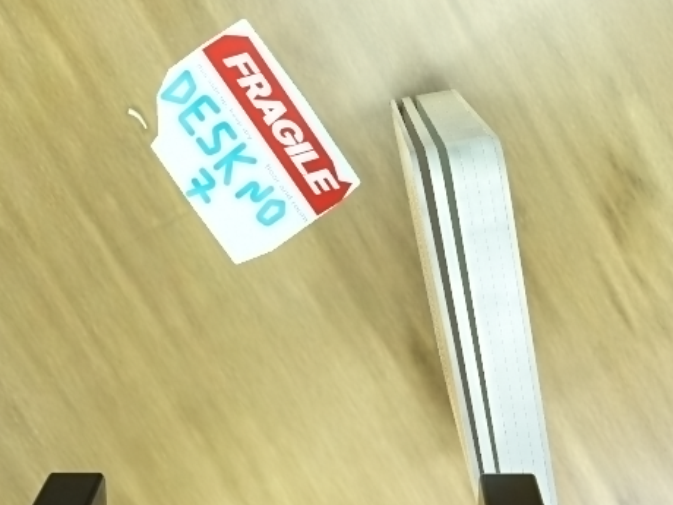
From the white book at (473, 234), how far is the point at (325, 407)? Roughly is fine.
Answer: ~0.12 m
The point at (325, 407) — depth? Roughly is fine.
Answer: ~0.35 m
How much distance separates the camera from the white book at (473, 234)? Roughly is fine.
Answer: ~0.23 m
Say whether the point at (404, 239) is located less than 0.83 m from the camera that shot this. True or false?
Answer: true
